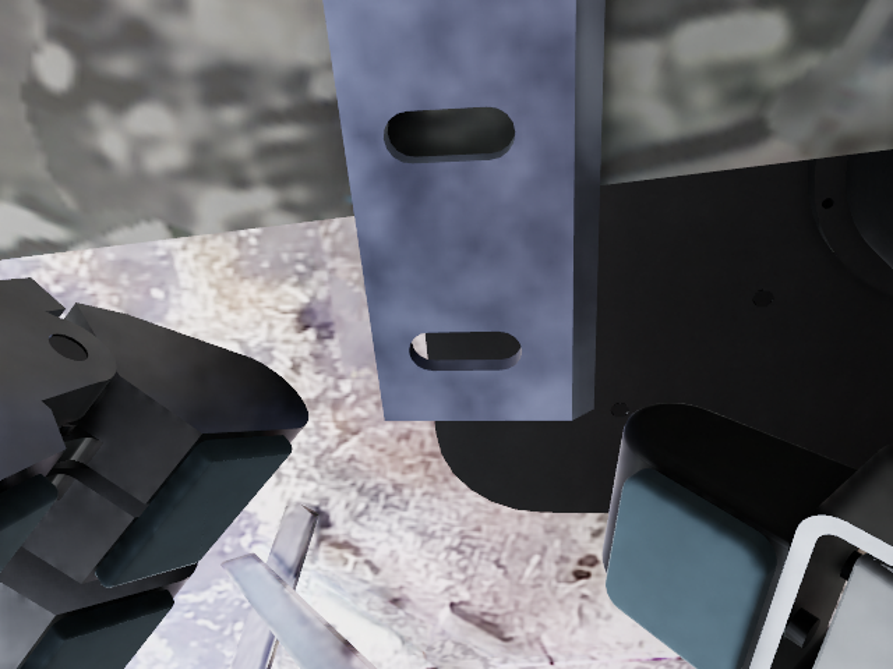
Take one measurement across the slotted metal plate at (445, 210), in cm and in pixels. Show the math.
True size ≈ 3.3 cm
Edge pixels: (353, 210), (599, 210)
Size in pixels = 599 − 353 = 246 px
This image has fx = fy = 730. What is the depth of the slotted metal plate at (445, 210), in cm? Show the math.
Distance from the camera = focal length × true size / size in pixels = 730 × 3.3 / 246 = 9.8 cm
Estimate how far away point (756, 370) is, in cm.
50.1
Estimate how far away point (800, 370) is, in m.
0.497
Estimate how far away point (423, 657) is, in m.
1.307
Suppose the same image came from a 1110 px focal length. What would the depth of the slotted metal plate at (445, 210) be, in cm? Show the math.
Distance from the camera = focal length × true size / size in pixels = 1110 × 3.3 / 246 = 14.9 cm
